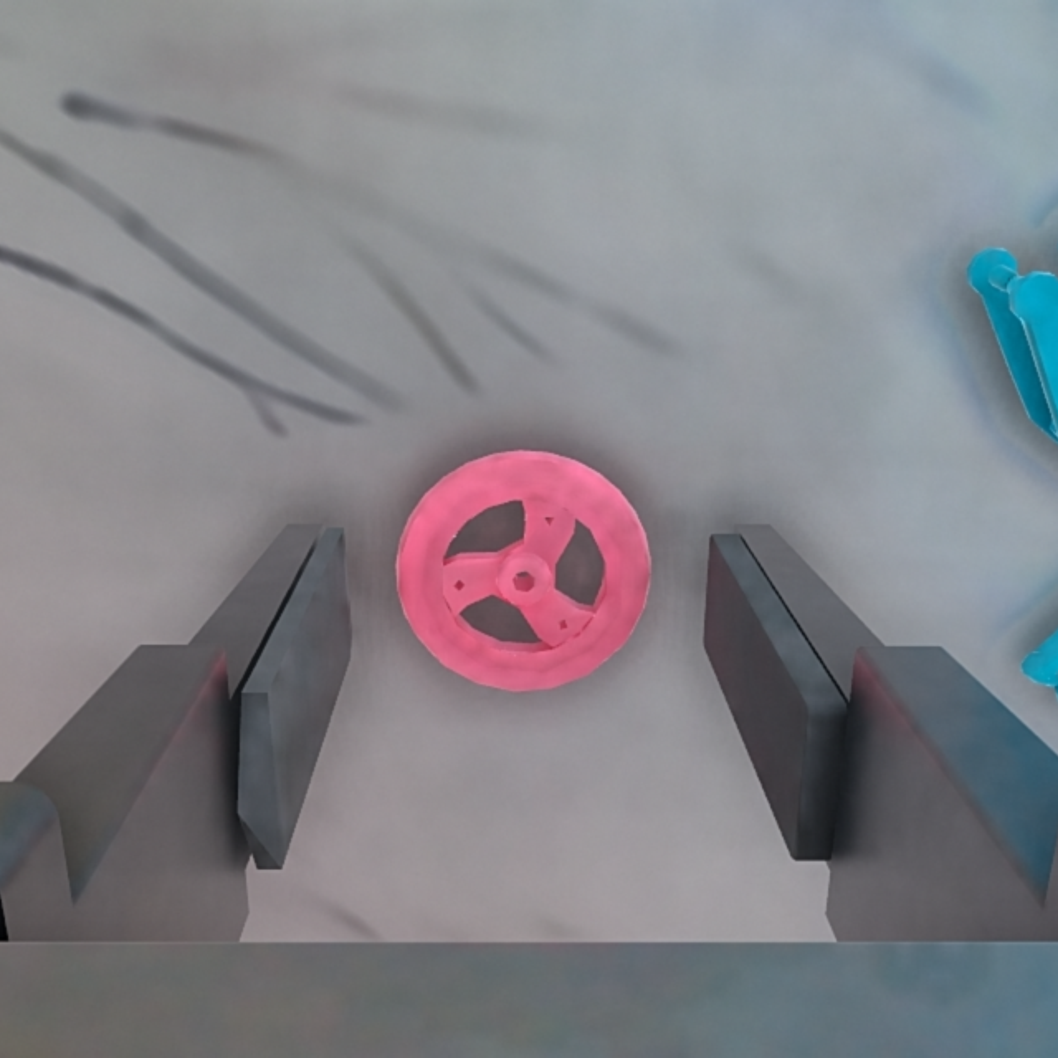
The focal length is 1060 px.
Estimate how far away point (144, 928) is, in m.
0.062
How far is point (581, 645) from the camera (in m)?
0.130
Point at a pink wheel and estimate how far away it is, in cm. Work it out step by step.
Position in the image: (428, 594)
Edges: (435, 657), (610, 482)
Size in the image = √((610 − 435)² + (657 − 482)²) = 247 px
Actual size ≈ 3.0 cm
Distance = focal length × actual size ÷ size in the image = 1060 × 3.0 ÷ 247 = 12.9 cm
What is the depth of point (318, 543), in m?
0.119
